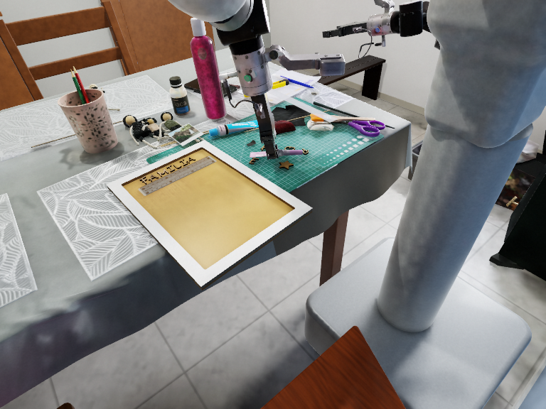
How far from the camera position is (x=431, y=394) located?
86.5 centimetres

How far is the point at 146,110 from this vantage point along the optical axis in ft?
3.112

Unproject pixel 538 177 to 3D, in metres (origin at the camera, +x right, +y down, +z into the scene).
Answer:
(0.959, -0.099, 1.232)

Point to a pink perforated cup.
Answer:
(90, 118)

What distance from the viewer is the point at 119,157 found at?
769 mm

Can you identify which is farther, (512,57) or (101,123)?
(101,123)

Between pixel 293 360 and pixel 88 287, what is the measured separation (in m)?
0.881

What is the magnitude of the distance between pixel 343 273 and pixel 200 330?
0.586m

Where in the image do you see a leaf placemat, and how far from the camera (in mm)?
(85,225), 606 mm

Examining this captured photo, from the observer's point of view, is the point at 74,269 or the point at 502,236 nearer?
the point at 74,269

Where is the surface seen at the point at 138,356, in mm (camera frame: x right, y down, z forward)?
(-483, 549, 1228)

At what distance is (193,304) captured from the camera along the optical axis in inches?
54.34

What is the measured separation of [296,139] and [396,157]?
0.258 meters

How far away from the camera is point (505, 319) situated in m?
1.008

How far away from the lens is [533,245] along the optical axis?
4.405 ft

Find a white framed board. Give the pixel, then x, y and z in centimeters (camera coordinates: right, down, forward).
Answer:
[234, 226], at (-6.6, 3.7, 58.0)

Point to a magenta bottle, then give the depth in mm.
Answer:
[210, 104], 855 mm

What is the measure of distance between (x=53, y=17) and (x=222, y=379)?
1379mm

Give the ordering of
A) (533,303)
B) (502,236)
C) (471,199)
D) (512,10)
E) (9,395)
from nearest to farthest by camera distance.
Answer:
(512,10)
(9,395)
(471,199)
(533,303)
(502,236)

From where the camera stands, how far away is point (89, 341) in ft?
1.785

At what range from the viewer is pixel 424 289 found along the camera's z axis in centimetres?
85.5
